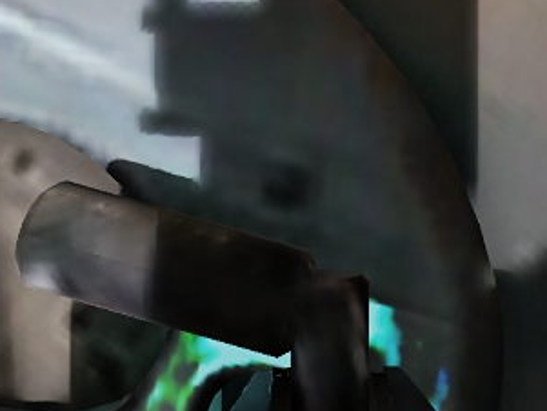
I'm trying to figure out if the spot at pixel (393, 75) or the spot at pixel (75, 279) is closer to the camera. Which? The spot at pixel (75, 279) sits closer.
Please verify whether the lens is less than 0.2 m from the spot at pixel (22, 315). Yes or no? yes
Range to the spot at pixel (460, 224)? It's roughly 0.114 m from the lens.
